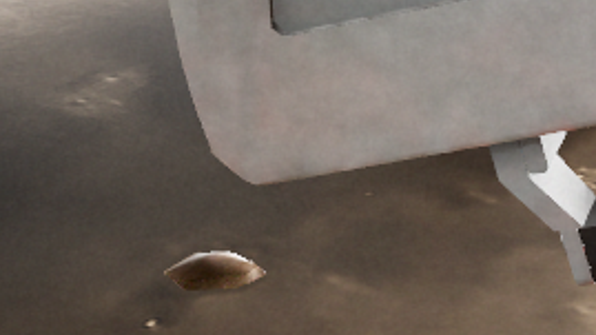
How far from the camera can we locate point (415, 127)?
0.571 meters

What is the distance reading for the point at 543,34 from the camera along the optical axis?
550 millimetres

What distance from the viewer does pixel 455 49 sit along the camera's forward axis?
559 millimetres

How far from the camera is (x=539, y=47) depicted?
55.2cm

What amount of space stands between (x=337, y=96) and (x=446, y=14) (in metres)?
0.037

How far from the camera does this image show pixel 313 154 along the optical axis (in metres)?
0.583

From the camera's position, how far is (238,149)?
58.8 centimetres

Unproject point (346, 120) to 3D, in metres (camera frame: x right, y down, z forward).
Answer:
(0.012, -0.012, 0.576)

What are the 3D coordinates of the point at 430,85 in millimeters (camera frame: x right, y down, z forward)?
(33, -20, 565)

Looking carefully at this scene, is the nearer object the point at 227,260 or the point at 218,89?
the point at 218,89

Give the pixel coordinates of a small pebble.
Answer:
(218, 276)

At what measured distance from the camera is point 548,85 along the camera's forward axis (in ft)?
1.821

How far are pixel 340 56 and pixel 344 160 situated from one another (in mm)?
29

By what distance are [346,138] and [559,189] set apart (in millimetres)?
56

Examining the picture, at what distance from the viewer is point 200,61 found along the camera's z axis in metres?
0.577
